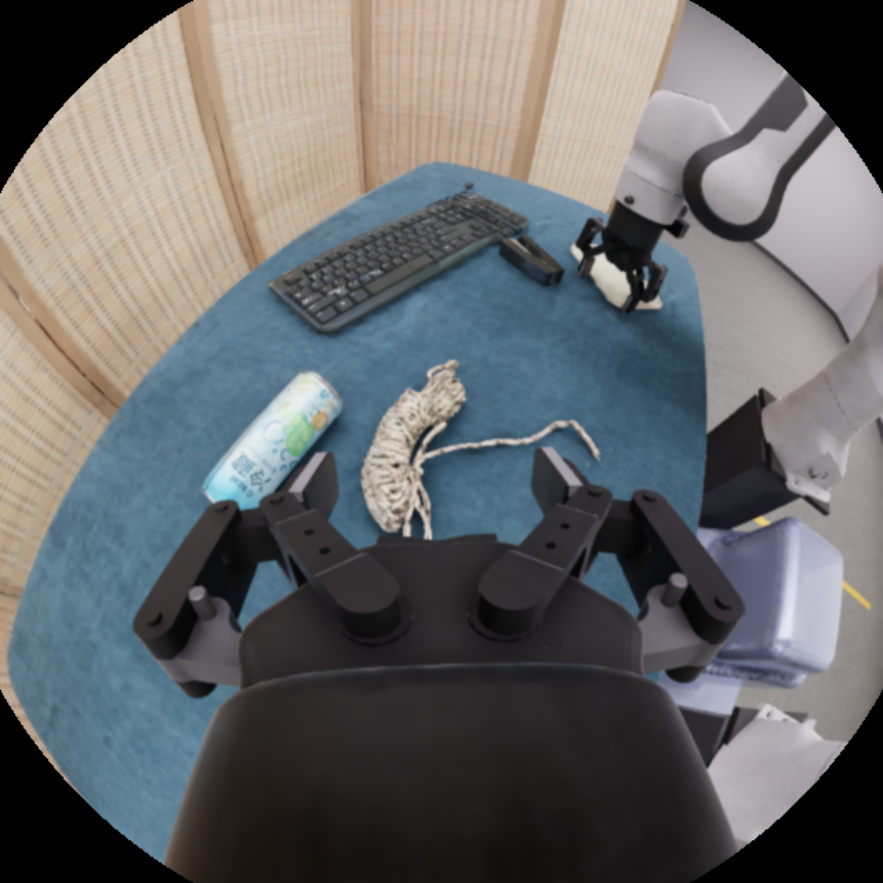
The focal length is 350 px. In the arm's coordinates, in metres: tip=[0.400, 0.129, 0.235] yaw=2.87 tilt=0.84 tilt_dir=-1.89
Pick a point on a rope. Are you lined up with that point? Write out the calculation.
Rope: at (387, 480)
Going straight down, the gripper lands at: (425, 535)
Offset right in the picture ~ -0.031 m
Offset up in the picture ~ 0.038 m
Picture right, in the arm's axes = (cos(yaw), sin(yaw)) = (cos(2.87), sin(2.87)) = (-0.963, 0.268)
Picture up, in the arm's axes = (-sin(yaw), cos(yaw)) = (-0.268, -0.963)
Move = offset right * picture right + offset up * picture up = -0.031 * (-0.963, 0.268) + 0.038 * (-0.268, -0.963) = (0.020, -0.045) m
Goal = tip + move = (0.400, 0.129) + (0.020, -0.045) = (0.420, 0.084) m
Length of the move = sqrt(0.020**2 + (-0.045)**2) = 0.049 m
Lined up (within 0.02 m)? 0.049 >= 0.02, so no
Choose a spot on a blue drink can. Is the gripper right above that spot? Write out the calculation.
Blue drink can: at (253, 468)
Going straight down, the gripper lands at: (425, 535)
Offset right in the picture ~ -0.145 m
Offset up in the picture ~ 0.042 m
Picture right, in the arm's axes = (cos(yaw), sin(yaw)) = (cos(2.87), sin(2.87)) = (-0.963, 0.268)
Picture up, in the arm's axes = (-sin(yaw), cos(yaw)) = (-0.268, -0.963)
Move = offset right * picture right + offset up * picture up = -0.145 * (-0.963, 0.268) + 0.042 * (-0.268, -0.963) = (0.128, -0.079) m
Goal = tip + move = (0.400, 0.129) + (0.128, -0.079) = (0.528, 0.050) m
Length of the move = sqrt(0.128**2 + (-0.079)**2) = 0.150 m
Lined up (within 0.02 m)? 0.150 >= 0.02, so no
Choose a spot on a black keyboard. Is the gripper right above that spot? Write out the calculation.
Black keyboard: at (415, 247)
Going straight down, the gripper lands at: (425, 535)
Offset right in the picture ~ -0.014 m
Offset up in the picture ~ 0.405 m
Picture right, in the arm's axes = (cos(yaw), sin(yaw)) = (cos(2.87), sin(2.87)) = (-0.963, 0.268)
Picture up, in the arm's axes = (-sin(yaw), cos(yaw)) = (-0.268, -0.963)
Move = offset right * picture right + offset up * picture up = -0.014 * (-0.963, 0.268) + 0.405 * (-0.268, -0.963) = (-0.095, -0.394) m
Goal = tip + move = (0.400, 0.129) + (-0.095, -0.394) = (0.305, -0.265) m
Length of the move = sqrt((-0.095)**2 + (-0.394)**2) = 0.405 m
Lined up (within 0.02 m)? 0.405 >= 0.02, so no
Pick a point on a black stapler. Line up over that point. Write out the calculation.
Black stapler: at (534, 258)
Going straight down, the gripper lands at: (425, 535)
Offset right in the picture ~ 0.161 m
Offset up in the picture ~ 0.383 m
Picture right, in the arm's axes = (cos(yaw), sin(yaw)) = (cos(2.87), sin(2.87)) = (-0.963, 0.268)
Picture up, in the arm's axes = (-sin(yaw), cos(yaw)) = (-0.268, -0.963)
Move = offset right * picture right + offset up * picture up = 0.161 * (-0.963, 0.268) + 0.383 * (-0.268, -0.963) = (-0.258, -0.326) m
Goal = tip + move = (0.400, 0.129) + (-0.258, -0.326) = (0.142, -0.197) m
Length of the move = sqrt((-0.258)**2 + (-0.326)**2) = 0.416 m
Lined up before the move (within 0.02 m)? 0.416 >= 0.02, so no
